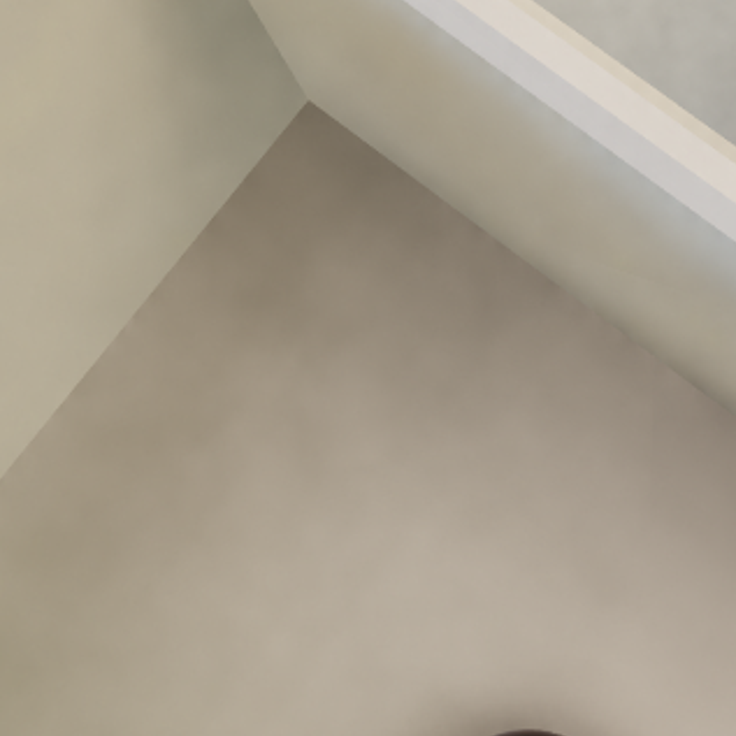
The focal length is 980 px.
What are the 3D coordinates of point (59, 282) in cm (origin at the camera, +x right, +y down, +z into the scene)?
(-4.8, -1.4, 16.5)

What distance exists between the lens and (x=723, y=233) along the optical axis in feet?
0.306

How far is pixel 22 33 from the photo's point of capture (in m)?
0.119

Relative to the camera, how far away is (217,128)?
173mm

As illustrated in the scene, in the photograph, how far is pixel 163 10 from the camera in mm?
138

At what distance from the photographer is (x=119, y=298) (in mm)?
187

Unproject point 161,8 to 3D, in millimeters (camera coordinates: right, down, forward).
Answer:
(-27, -49, 137)

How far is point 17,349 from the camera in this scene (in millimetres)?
169

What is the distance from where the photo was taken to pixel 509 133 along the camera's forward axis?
116 mm

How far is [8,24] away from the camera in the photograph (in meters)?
0.117

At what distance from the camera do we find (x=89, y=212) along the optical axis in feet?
0.519
